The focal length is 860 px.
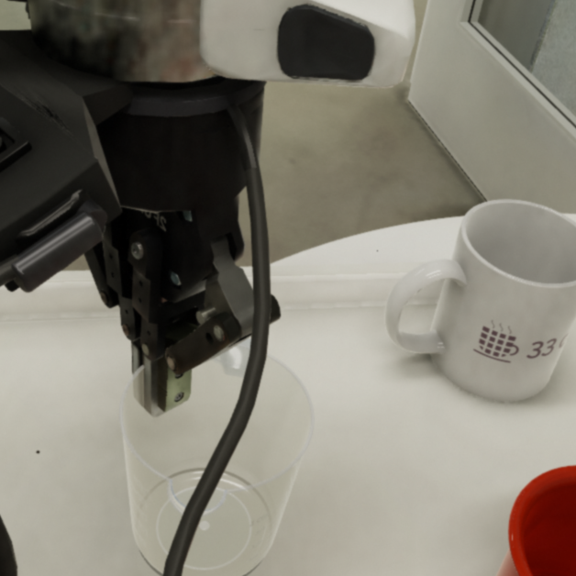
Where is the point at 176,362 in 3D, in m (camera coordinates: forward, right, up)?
(0.357, -0.046, -0.030)

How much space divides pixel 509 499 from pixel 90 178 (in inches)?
13.39

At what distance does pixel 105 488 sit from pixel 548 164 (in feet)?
4.840

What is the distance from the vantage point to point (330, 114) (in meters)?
2.220

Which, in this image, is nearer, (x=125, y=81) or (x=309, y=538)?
(x=125, y=81)

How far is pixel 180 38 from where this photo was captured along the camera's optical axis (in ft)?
0.845

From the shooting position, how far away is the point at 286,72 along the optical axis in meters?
0.268

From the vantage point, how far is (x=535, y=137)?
1772 mm

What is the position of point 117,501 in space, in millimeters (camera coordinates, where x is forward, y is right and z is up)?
(448, -86, -108)

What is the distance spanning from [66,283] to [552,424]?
0.305 metres

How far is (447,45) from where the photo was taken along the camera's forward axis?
81.70 inches

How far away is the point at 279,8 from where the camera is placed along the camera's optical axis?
25.6 cm

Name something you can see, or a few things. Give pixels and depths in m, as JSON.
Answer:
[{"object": "white mug", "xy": [546, 280], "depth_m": 0.545}]

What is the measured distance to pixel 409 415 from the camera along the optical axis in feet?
1.681

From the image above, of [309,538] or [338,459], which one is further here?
[338,459]

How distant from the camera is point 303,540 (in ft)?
1.454

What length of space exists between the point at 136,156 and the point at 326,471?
248 mm

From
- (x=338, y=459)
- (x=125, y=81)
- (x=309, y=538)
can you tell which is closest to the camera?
(x=125, y=81)
